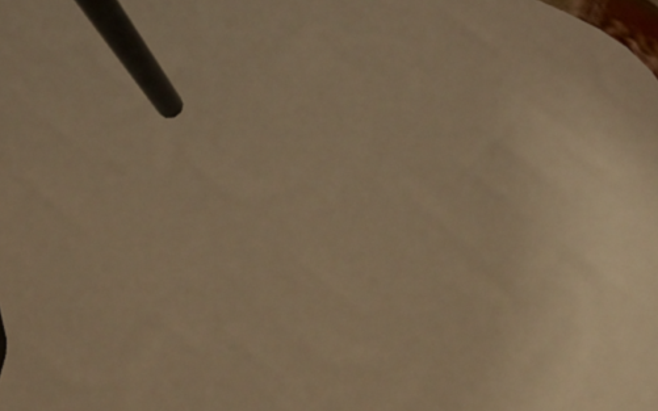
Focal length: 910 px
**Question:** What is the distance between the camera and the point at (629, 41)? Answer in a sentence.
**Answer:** The depth is 726 mm.

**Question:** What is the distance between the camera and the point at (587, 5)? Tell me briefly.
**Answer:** Looks like 721 mm.

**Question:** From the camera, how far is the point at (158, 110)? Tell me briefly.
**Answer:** Somewhere near 796 mm.

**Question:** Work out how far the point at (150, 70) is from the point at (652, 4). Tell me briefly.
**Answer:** Straight line: 382 mm.

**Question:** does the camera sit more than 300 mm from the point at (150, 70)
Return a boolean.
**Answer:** true

